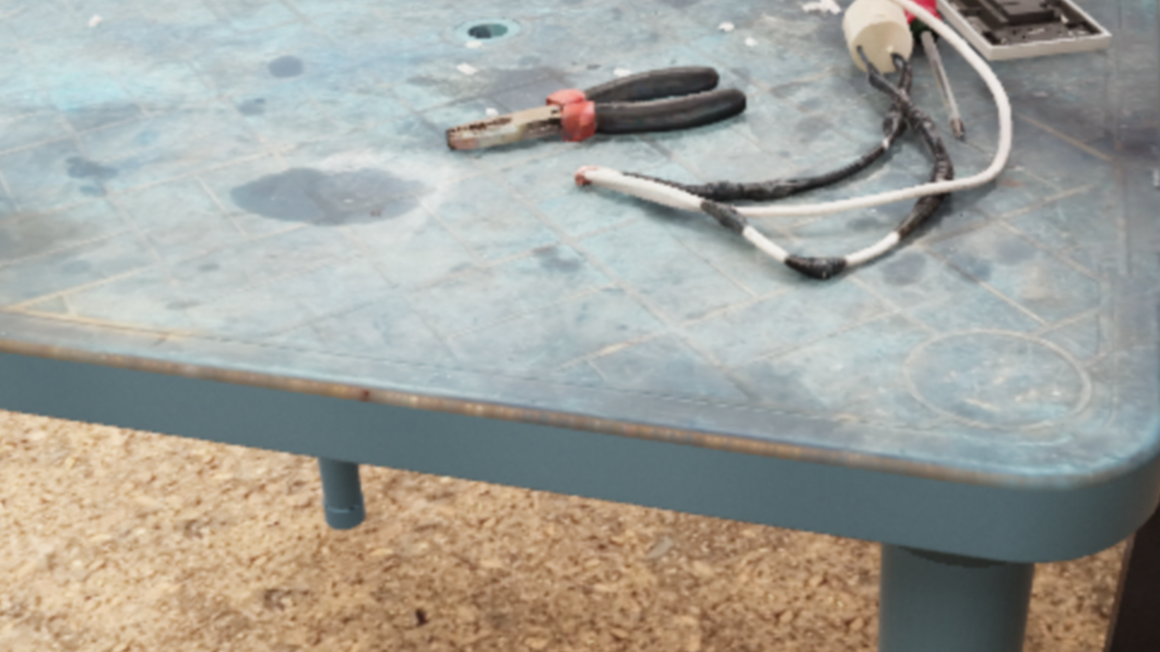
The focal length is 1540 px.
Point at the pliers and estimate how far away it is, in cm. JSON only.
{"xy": [655, 90], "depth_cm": 87.4}
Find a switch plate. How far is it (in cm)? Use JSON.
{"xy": [968, 3], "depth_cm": 95.4}
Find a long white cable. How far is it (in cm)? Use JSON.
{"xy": [848, 203], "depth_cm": 72.7}
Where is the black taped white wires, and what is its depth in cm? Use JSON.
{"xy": [725, 193], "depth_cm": 77.0}
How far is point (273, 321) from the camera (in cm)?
71.9
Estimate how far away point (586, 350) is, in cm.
67.6
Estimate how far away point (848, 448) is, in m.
0.603
